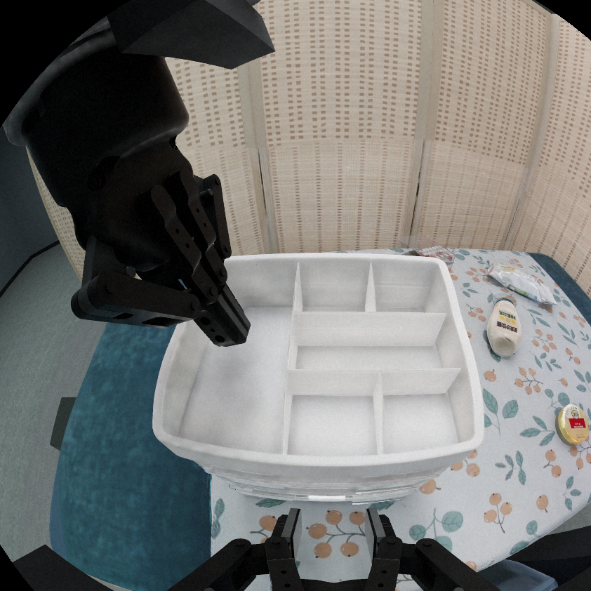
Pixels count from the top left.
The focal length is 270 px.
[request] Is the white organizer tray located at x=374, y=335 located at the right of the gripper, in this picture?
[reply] yes
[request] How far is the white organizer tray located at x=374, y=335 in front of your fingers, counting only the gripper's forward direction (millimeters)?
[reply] 49 mm
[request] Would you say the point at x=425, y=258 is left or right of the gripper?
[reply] right
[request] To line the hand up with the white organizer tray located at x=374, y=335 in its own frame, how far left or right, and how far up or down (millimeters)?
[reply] 32 mm right; 130 mm up
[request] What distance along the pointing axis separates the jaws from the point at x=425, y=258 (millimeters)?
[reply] 45 mm
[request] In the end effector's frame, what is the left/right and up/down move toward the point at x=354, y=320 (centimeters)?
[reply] 1.5 cm right; 13.9 cm up
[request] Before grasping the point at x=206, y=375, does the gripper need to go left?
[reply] yes
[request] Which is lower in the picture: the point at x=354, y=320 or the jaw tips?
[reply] the jaw tips
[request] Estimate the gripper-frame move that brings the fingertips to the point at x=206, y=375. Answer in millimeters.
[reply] 102 mm left; 96 mm up; 43 mm forward
